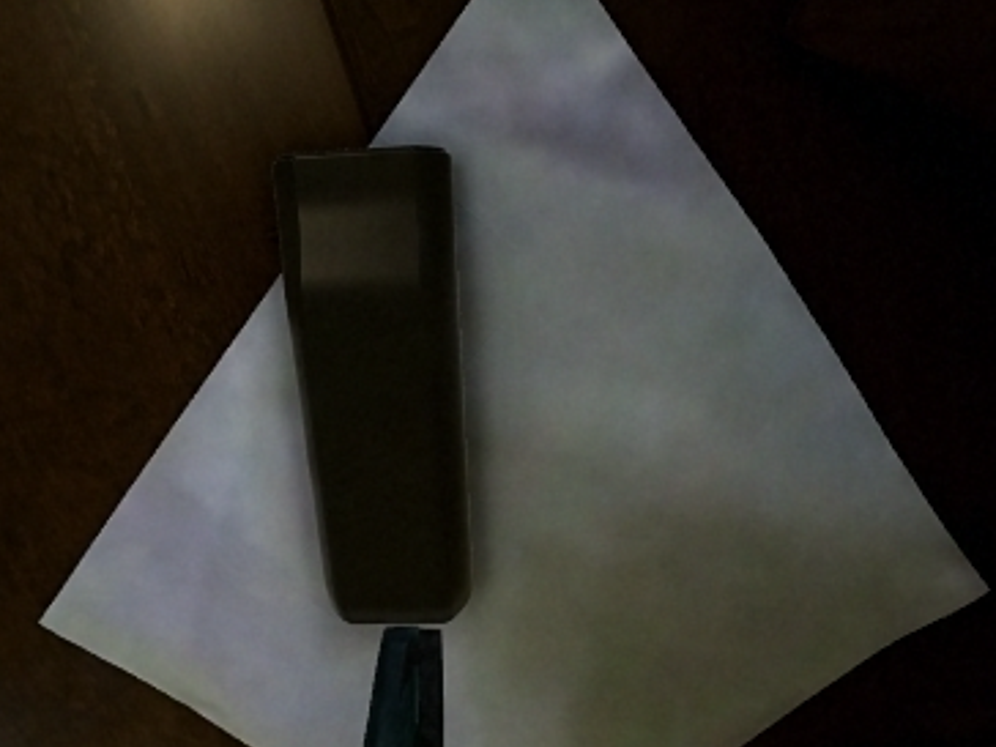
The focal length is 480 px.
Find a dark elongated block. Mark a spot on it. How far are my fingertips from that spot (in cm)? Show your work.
Where the fingertips would meet: at (413, 664), depth ≈ 9.7 cm
Dark elongated block: at (348, 288), depth ≈ 13.6 cm
Forward = object depth − fingertip depth = 13.6 − 9.7 = 3.9 cm
Right of the fingertips ≈ -2.1 cm
Down from the fingertips ≈ -7.7 cm
Straight-line distance = √(forward² + right² + down²) = √(3.9² + (-2.1)² + (-7.7)²) = 8.9 cm
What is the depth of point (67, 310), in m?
0.166
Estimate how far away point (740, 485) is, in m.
0.181
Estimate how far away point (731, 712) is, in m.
0.204
